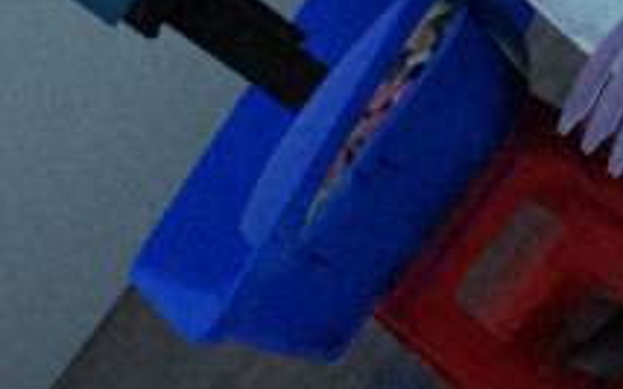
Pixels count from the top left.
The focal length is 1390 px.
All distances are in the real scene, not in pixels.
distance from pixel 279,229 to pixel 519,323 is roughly 60 centimetres
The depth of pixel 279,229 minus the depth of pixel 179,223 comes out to -43 centimetres.
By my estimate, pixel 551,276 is 186 centimetres from the camera.
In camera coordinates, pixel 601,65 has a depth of 81 centimetres.
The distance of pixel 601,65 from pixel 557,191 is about 105 centimetres.
